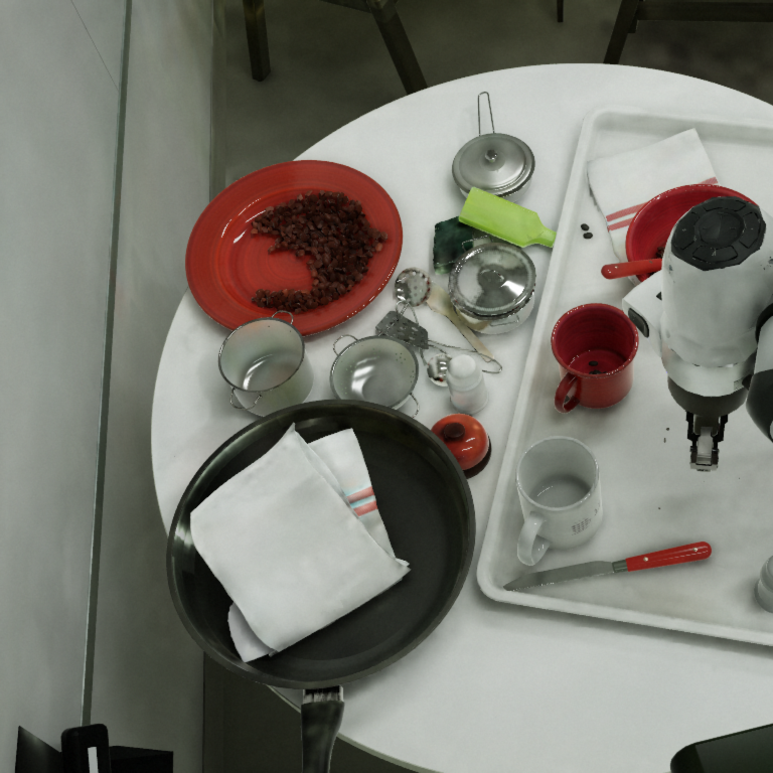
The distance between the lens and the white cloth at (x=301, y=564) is 1.27 m.
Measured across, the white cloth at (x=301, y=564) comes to 0.17 m.
